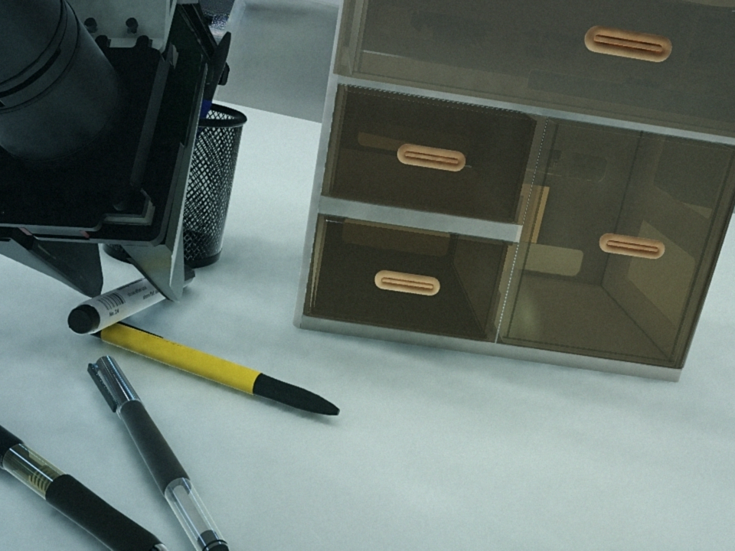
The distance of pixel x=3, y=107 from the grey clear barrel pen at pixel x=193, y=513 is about 163mm.
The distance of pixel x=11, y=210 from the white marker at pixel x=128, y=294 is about 78mm.
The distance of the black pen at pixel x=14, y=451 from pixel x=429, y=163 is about 239mm.
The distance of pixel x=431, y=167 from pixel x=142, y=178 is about 150mm.
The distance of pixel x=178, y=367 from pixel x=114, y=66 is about 140mm.
